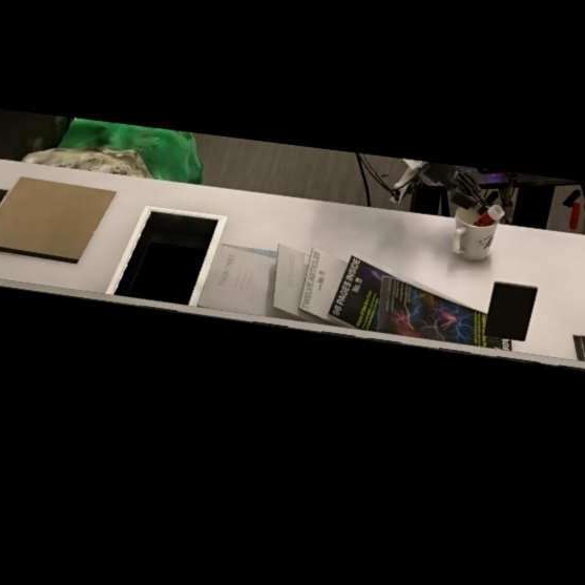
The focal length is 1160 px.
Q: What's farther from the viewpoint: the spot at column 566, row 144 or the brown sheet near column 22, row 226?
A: brown sheet near column 22, row 226
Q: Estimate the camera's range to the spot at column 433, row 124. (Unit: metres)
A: 1.82
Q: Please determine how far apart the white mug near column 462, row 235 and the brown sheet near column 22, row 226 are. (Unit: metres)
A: 0.94
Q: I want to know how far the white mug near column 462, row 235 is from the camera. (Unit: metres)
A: 2.47
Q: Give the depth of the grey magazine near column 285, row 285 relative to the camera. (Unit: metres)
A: 2.21
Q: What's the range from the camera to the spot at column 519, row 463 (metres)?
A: 2.22
